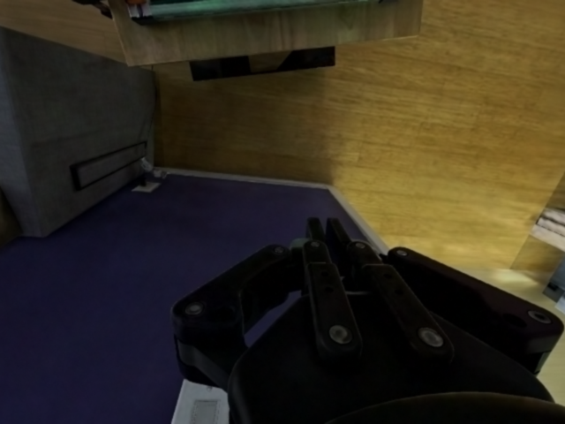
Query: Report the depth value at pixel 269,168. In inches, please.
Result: Roughly 55.1 inches
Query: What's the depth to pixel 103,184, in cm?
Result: Roughly 87.1 centimetres
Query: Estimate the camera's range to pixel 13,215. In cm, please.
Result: Roughly 59.5 centimetres
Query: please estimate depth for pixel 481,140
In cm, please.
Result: Roughly 143.4 centimetres
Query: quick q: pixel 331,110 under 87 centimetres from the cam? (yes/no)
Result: No
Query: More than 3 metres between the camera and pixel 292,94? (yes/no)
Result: No
